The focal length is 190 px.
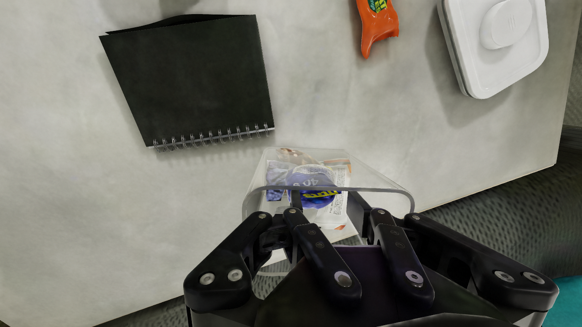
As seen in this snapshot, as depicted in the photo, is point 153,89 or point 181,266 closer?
point 153,89

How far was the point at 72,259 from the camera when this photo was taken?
34.7 cm

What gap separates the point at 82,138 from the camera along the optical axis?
0.908 ft

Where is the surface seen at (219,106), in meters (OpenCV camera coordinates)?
(-0.094, -0.075, 0.256)

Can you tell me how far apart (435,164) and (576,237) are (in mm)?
461

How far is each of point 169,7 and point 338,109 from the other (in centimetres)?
24.8

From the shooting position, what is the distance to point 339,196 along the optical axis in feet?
0.892

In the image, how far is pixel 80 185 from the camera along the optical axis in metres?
0.300

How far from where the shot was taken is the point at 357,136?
310 millimetres

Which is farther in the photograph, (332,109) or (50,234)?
(50,234)

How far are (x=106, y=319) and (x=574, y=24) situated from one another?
960 millimetres

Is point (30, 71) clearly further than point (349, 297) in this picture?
Yes

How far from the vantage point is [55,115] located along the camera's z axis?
26.3 cm

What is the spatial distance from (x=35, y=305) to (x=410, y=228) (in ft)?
2.198

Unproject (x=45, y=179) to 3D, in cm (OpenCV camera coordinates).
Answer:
(-37.1, 2.4, 29.3)

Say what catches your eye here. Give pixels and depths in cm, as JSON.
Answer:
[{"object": "black notebook", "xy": [228, 95], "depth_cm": 25.2}, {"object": "orange packet", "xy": [378, 26], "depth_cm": 23.4}]

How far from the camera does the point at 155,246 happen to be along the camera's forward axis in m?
0.352

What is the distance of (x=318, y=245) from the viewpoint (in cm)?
8.3
